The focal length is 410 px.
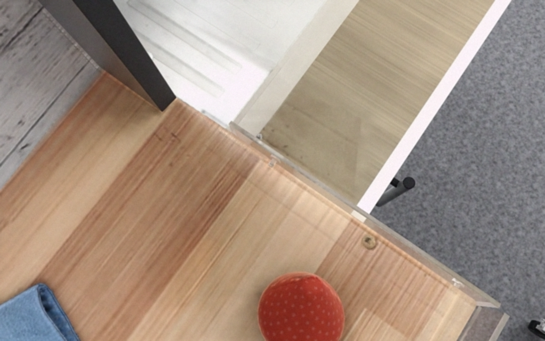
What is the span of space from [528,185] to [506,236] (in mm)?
117

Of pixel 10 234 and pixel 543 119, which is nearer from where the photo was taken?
pixel 10 234

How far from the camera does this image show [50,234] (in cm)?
23.0

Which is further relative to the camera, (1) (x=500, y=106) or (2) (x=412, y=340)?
(1) (x=500, y=106)

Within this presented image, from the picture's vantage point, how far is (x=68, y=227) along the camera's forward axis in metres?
0.231

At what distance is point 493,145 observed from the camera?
852 millimetres

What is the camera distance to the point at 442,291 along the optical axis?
21.9 cm

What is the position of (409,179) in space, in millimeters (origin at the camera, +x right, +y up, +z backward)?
(132, -8, -398)

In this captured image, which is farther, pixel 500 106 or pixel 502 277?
pixel 500 106

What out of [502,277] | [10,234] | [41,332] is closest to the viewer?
[41,332]

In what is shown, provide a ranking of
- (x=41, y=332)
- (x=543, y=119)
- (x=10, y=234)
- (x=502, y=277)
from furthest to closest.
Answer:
1. (x=543, y=119)
2. (x=502, y=277)
3. (x=10, y=234)
4. (x=41, y=332)

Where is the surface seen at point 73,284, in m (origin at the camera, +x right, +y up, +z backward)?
(-0.108, -0.062, -0.224)

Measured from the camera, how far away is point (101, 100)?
0.813 ft

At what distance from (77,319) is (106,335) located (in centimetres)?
1.8

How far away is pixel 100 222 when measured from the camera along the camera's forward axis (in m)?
0.231

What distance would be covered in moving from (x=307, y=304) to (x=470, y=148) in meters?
0.787

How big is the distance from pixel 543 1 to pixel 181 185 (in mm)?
1027

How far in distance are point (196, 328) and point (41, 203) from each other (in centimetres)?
11.3

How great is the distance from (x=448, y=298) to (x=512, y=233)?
70.6 centimetres

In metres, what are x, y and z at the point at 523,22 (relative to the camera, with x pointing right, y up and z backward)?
(0.555, 0.327, -0.913)

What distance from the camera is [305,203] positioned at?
231 millimetres

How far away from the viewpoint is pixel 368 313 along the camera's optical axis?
217 mm

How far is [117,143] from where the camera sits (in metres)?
0.241
